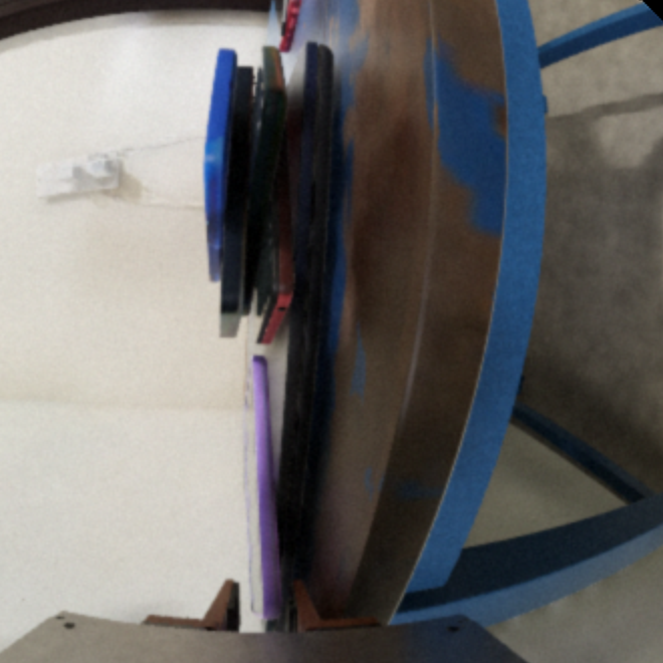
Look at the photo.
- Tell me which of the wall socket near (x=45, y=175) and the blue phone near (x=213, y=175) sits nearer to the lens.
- the blue phone
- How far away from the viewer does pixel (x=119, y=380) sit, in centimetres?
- 81.0 centimetres
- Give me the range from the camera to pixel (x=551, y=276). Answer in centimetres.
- 90.1 centimetres
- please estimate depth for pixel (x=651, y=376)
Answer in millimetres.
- 586 millimetres
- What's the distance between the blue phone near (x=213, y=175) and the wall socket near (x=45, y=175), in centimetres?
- 86.9 centimetres
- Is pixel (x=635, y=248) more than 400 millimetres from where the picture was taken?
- yes
